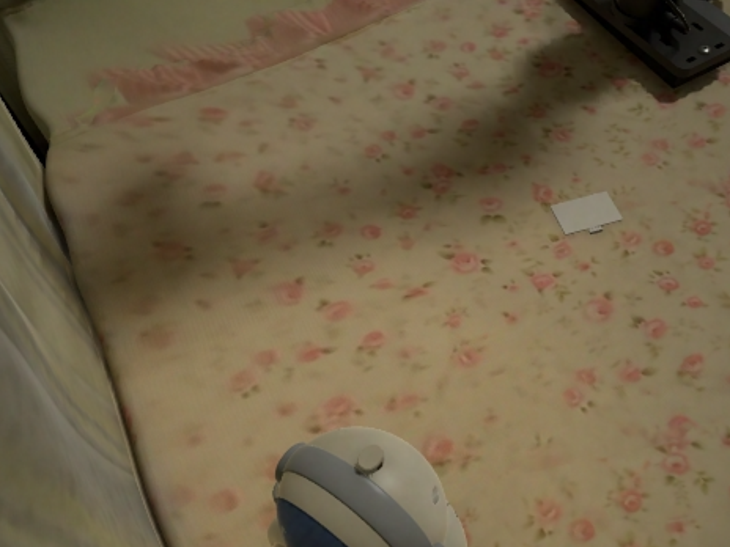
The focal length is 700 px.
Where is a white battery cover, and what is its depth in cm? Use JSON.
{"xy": [575, 212], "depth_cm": 64.2}
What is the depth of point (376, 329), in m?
0.599
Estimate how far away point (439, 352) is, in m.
0.581
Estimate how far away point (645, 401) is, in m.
0.547
